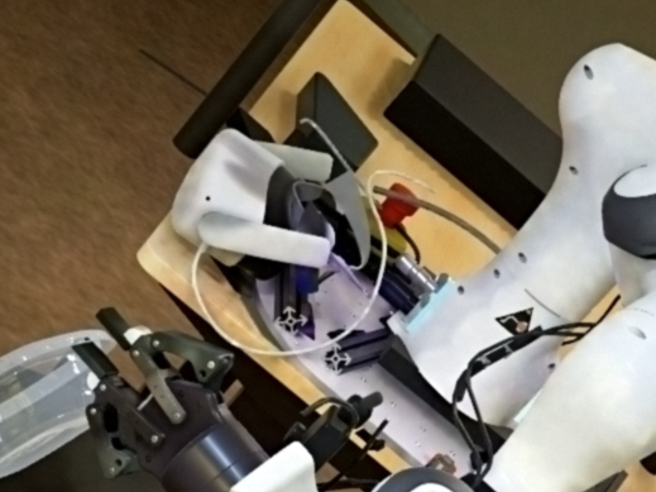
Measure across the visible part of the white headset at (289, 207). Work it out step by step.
True size ≈ 20.9 cm
Opposite edges: (173, 204), (365, 209)
Apparent size = √((365 - 173)² + (209 - 204)²) = 192 px
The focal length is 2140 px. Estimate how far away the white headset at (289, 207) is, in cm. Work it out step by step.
Distance from the camera = focal length × true size / apparent size = 2140 × 20.9 / 192 = 232.9 cm
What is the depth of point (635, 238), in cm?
175.5
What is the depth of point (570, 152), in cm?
208.7
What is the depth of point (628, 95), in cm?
203.0
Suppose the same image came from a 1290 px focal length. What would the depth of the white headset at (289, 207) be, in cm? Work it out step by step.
Distance from the camera = focal length × true size / apparent size = 1290 × 20.9 / 192 = 140.4 cm
